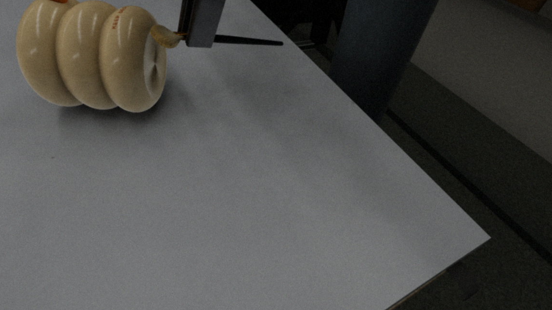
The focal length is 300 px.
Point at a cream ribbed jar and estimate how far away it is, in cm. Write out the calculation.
Location: (88, 47)
Endpoints: (81, 104), (102, 1)
Span in pixels = √((102 - 81)² + (104 - 1)²) = 105 px
True span ≈ 9.8 cm
Distance from the camera = focal length · true span / span in pixels = 300 · 9.8 / 105 = 28.0 cm
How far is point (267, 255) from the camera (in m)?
0.240
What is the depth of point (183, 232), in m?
0.242
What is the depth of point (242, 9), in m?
0.568
